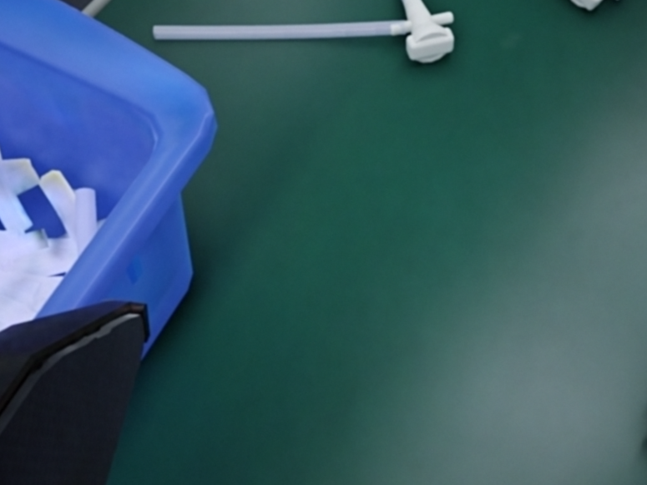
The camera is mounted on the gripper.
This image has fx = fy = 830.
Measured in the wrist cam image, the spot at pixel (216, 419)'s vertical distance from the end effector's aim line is seven centimetres down.
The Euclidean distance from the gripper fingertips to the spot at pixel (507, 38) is sixteen centimetres.
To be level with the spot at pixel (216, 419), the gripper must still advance six centimetres.
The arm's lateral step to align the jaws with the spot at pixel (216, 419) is six centimetres left.
